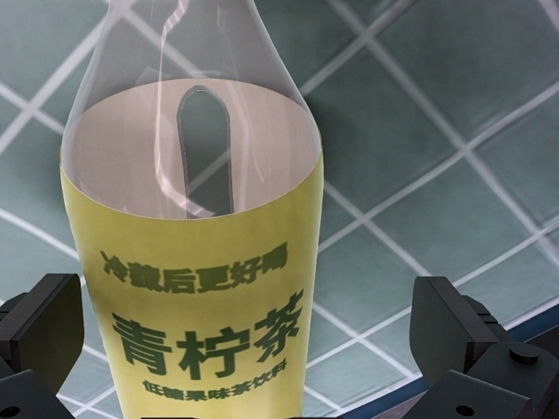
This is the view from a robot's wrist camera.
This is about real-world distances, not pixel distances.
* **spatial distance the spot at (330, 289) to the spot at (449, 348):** 85 millimeters
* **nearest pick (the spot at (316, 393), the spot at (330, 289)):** the spot at (330, 289)
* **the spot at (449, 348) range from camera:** 118 millimeters
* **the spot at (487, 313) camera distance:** 130 millimeters
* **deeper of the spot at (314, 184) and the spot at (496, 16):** the spot at (496, 16)
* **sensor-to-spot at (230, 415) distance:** 146 millimeters
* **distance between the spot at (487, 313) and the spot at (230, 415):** 70 millimeters
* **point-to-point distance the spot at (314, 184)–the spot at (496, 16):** 67 millimeters
